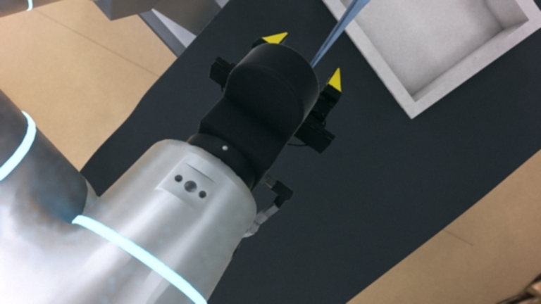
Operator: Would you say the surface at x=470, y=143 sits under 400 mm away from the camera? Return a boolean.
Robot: False
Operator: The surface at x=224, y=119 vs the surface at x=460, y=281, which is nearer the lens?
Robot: surface at x=224, y=119
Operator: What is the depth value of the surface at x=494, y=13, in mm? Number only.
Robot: 612
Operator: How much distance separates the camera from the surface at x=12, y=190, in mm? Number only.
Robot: 179
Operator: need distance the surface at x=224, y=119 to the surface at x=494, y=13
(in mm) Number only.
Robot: 653
